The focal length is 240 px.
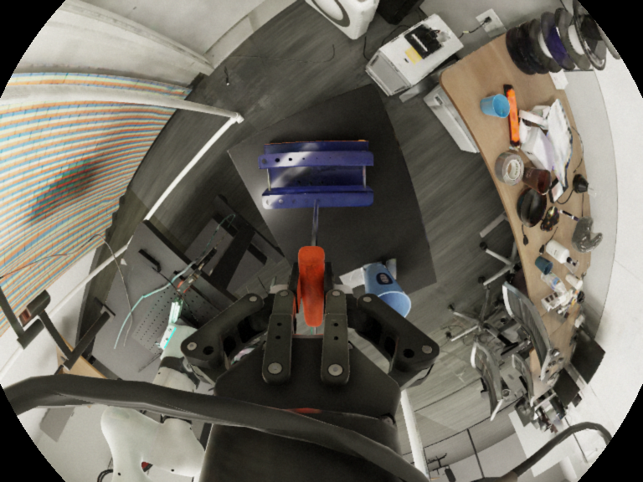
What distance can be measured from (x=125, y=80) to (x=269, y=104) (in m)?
0.818

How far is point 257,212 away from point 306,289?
4.643 ft

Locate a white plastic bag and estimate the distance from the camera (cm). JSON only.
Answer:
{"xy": [560, 123], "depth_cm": 50.2}

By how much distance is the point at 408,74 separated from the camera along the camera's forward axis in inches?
32.95

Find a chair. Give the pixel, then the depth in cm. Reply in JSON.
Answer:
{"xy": [487, 342], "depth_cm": 145.2}

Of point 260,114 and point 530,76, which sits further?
point 260,114

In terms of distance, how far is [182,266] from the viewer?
54.0 centimetres

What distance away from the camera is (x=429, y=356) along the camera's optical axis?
9.8cm

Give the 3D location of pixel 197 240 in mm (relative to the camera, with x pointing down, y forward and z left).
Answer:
(-2, 1265, 713)

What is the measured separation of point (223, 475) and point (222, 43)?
5.534ft

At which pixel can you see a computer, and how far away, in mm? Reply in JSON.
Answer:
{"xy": [385, 68], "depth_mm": 935}

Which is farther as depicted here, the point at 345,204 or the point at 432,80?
the point at 432,80

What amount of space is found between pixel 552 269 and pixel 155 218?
2602mm

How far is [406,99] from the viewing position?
46.65 inches

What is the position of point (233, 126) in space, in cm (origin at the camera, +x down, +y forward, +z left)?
(-68.2, 127.2, 52.7)

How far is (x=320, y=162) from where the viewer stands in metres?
0.379

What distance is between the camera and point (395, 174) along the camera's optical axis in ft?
1.524

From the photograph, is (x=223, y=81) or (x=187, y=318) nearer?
(x=187, y=318)

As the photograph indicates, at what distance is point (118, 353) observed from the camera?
75.0 cm

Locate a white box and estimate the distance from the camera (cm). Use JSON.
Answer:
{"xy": [539, 142], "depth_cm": 56.5}

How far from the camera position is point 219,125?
1262mm

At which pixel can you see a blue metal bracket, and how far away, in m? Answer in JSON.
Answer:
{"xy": [329, 184], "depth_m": 0.472}
